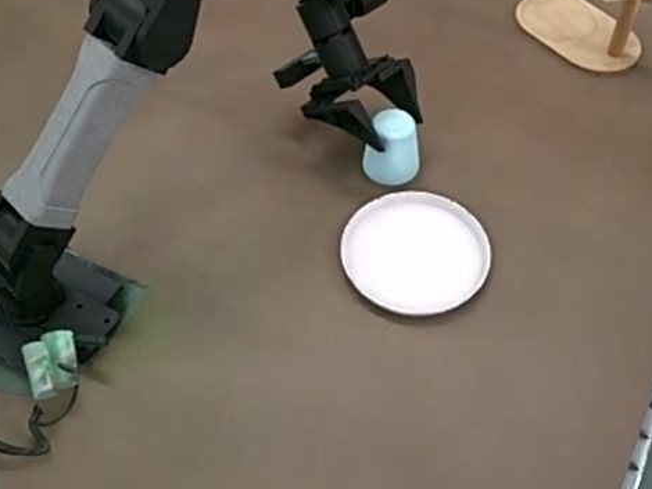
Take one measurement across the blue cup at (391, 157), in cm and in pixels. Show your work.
Physical size: about 10.2 cm
Edge pixels: (391, 109), (391, 185)
Size in pixels = 185 - 109 = 76 px
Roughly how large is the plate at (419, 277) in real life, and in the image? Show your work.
Physical size: about 18.3 cm
Edge pixels: (341, 254), (489, 254)
Size in pixels = 489 - 341 = 148 px
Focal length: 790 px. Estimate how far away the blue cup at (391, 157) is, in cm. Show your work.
Distance from the camera = focal length * physical size / size in pixels = 790 * 10.2 / 76 = 106.0 cm
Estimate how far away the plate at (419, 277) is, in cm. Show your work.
Distance from the camera = focal length * physical size / size in pixels = 790 * 18.3 / 148 = 97.7 cm
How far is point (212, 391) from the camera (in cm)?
86.6
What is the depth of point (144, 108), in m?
1.144
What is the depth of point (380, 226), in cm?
101.3
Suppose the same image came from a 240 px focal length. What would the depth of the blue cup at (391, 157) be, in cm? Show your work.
Distance from the camera = focal length * physical size / size in pixels = 240 * 10.2 / 76 = 32.2 cm
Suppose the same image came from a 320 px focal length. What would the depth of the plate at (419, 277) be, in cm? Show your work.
Distance from the camera = focal length * physical size / size in pixels = 320 * 18.3 / 148 = 39.6 cm
